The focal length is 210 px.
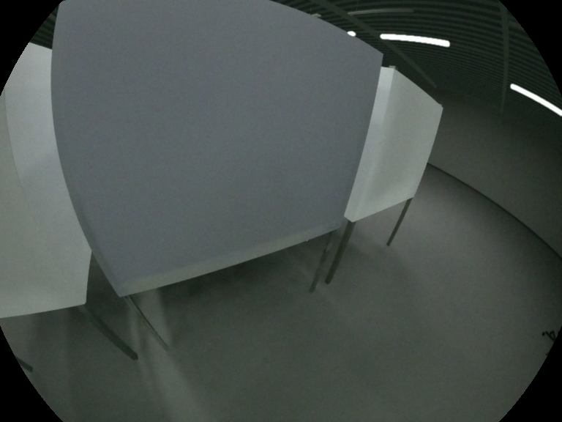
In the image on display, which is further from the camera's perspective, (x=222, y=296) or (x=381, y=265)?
(x=381, y=265)

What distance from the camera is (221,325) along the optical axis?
1.284 meters

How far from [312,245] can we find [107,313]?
2.038 m

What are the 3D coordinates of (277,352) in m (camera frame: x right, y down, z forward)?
(-0.022, 0.940, 1.169)

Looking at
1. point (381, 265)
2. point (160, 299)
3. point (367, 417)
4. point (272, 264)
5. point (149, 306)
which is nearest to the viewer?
point (367, 417)

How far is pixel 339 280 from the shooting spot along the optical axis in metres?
1.789

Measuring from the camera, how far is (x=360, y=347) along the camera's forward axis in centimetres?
122.4

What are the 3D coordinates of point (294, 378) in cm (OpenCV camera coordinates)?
(8.5, 105.1, 102.0)

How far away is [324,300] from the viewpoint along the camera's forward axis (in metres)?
1.583

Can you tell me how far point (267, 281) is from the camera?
169.3 centimetres

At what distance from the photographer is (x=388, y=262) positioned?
2044 millimetres

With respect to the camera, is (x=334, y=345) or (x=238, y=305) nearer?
(x=334, y=345)

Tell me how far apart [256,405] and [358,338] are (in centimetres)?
87.2

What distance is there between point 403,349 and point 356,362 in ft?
1.427

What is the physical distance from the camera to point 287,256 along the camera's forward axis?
6.525 feet

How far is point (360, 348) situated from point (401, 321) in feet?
1.611

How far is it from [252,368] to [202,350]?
1.150 ft

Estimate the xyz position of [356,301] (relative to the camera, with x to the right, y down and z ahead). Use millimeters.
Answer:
(647, 772, 1594)

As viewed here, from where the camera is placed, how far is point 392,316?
57.32 inches

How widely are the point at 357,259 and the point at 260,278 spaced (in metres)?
1.033

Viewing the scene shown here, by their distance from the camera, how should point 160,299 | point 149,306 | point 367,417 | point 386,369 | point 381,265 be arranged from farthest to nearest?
point 381,265 → point 160,299 → point 149,306 → point 386,369 → point 367,417

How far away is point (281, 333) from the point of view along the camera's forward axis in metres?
1.299
